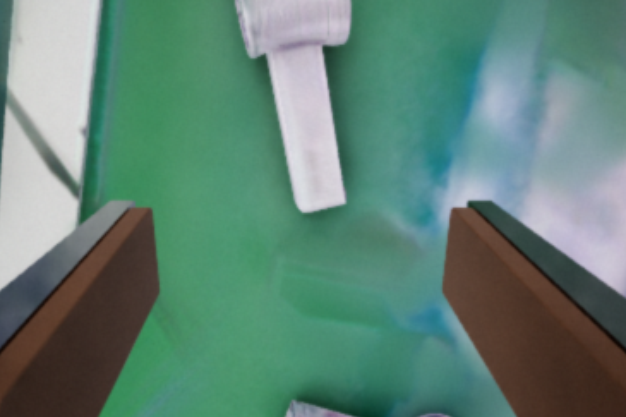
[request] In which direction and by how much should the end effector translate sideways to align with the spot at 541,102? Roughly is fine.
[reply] Maybe 7 inches to the right.
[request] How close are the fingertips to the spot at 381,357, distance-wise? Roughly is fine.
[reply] Something like 13 inches.
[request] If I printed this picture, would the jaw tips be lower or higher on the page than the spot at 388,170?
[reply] In the picture, the jaw tips appear lower than the spot at 388,170.
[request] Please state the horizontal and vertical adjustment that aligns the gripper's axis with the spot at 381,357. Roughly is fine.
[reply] Shift 3 inches to the right and 8 inches down.
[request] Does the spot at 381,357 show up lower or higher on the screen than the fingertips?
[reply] In the 2D image, the spot at 381,357 appears lower than the fingertips.
